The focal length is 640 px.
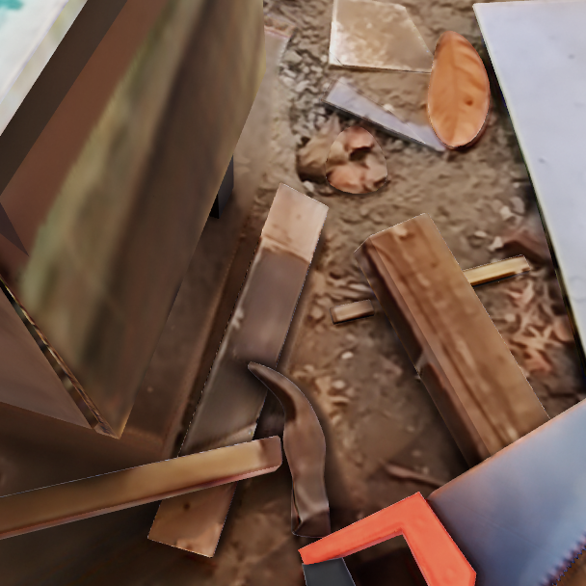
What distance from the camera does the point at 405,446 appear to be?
0.517 metres

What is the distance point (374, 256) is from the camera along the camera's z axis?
0.534 meters

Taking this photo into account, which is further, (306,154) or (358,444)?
(306,154)

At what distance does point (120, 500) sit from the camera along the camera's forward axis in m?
0.424

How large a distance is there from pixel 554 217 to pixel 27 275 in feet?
1.599

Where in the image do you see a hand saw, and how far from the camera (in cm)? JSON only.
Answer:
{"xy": [572, 479], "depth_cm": 45.4}

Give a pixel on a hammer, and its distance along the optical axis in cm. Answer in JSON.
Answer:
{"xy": [10, 523], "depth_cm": 39.7}

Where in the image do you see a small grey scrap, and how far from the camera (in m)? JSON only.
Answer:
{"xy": [341, 93], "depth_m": 0.686}

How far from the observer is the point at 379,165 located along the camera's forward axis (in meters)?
0.638

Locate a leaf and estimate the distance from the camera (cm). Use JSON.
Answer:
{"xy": [462, 98], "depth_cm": 67.4}

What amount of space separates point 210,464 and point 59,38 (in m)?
0.317

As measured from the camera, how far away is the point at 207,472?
1.478 feet

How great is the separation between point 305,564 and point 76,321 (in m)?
0.261

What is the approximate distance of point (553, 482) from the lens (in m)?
0.455

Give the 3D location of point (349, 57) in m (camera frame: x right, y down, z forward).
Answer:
(0.062, -0.256, 0.710)

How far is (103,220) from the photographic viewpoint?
28.7 cm

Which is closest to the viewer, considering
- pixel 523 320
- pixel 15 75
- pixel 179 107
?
pixel 15 75

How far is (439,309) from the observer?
1.688 feet

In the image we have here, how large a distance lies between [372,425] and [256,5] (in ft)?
1.060

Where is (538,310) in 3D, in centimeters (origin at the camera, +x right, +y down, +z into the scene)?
(22.2, 1.6, 57.2)

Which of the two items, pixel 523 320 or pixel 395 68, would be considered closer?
pixel 523 320

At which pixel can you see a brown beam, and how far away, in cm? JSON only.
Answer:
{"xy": [411, 287], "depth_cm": 51.9}
